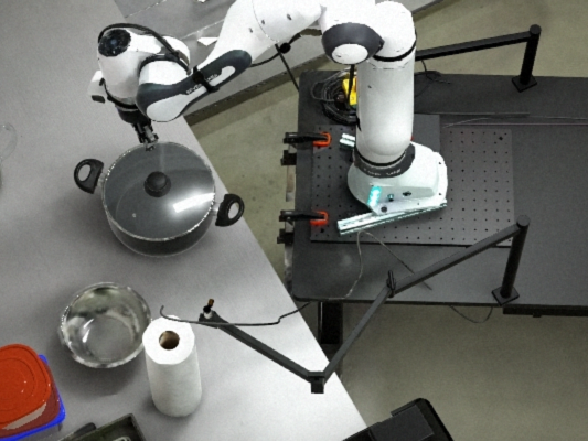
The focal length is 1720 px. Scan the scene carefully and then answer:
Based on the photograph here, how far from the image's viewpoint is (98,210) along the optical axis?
12.632 feet

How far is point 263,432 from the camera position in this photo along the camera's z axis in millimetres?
3602

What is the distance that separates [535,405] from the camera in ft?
15.117

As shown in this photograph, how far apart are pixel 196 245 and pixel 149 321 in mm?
248

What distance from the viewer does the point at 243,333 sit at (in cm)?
332.9

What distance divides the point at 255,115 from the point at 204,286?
4.438 ft

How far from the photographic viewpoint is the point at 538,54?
5130mm

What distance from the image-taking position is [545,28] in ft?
16.977

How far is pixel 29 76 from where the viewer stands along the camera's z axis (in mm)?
4015

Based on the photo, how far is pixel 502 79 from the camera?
4063mm

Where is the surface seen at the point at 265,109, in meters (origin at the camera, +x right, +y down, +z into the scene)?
(-0.084, -0.325, 5.043)

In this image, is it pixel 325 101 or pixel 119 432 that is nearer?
pixel 119 432

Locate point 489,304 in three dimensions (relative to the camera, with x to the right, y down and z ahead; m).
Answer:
(0.430, 0.186, 3.789)

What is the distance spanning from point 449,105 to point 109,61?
97.3 centimetres

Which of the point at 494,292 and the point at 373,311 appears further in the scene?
the point at 494,292

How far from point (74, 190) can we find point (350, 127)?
0.651m
